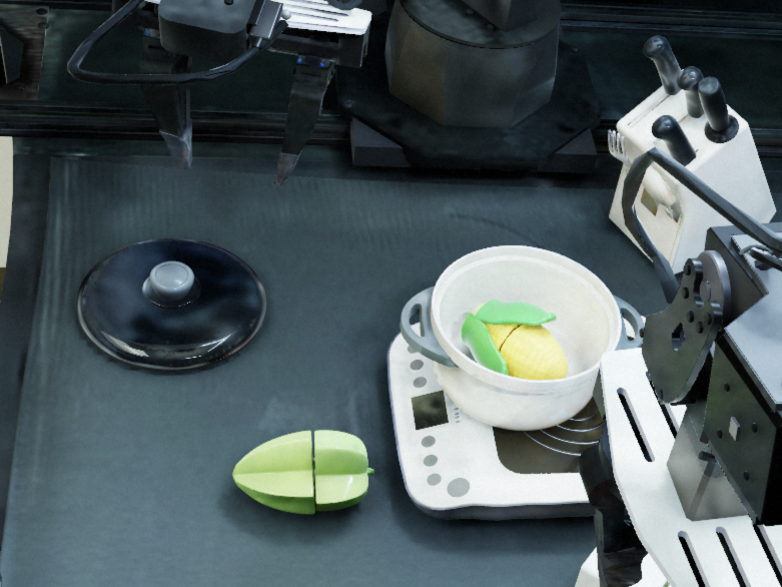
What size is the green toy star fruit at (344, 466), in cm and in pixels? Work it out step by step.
Physical size ≈ 4.4 cm
Edges: (344, 432), (344, 507)
Size in pixels = 507 - 432 = 75 px
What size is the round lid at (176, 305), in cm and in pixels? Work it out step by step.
Physical size ≈ 12.1 cm
Edges: (76, 305), (266, 305)
Size in pixels = 266 - 76 = 190 px
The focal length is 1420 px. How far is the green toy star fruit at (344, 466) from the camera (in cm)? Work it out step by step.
Depth = focal length * physical size / size in pixels = 1420 * 4.4 / 75 = 83.3 cm
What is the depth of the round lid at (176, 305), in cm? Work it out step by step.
Depth = focal length * physical size / size in pixels = 1420 * 12.1 / 190 = 90.4 cm
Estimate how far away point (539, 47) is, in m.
1.051
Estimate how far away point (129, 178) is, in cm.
102.4
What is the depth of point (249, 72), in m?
1.138
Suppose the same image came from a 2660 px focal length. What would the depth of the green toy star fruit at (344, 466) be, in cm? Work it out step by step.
Depth = focal length * physical size / size in pixels = 2660 * 4.4 / 75 = 156.1 cm
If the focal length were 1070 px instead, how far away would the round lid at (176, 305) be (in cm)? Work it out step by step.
Depth = focal length * physical size / size in pixels = 1070 * 12.1 / 190 = 68.1 cm
